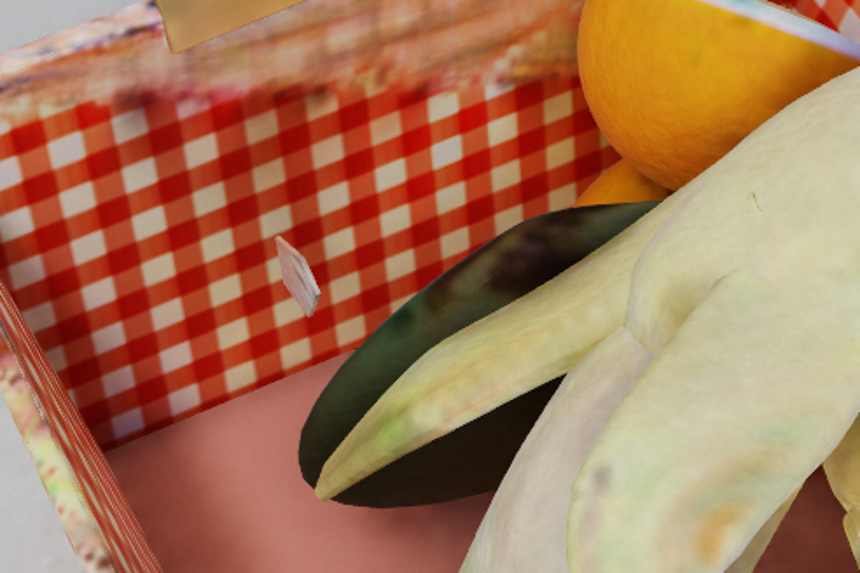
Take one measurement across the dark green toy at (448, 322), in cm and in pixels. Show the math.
Actual size ~ 6.4 cm
Edges: (299, 445), (592, 204)
Size in the image = sqrt((592 - 299)**2 + (445 - 204)**2) = 379 px
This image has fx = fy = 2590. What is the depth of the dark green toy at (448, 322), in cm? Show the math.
Depth = focal length * actual size / size in the image = 2590 * 6.4 / 379 = 43.7 cm
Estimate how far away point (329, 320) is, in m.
0.485
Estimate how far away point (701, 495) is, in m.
0.349
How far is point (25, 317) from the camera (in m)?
0.450
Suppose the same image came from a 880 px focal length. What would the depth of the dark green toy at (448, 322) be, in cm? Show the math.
Depth = focal length * actual size / size in the image = 880 * 6.4 / 379 = 14.9 cm
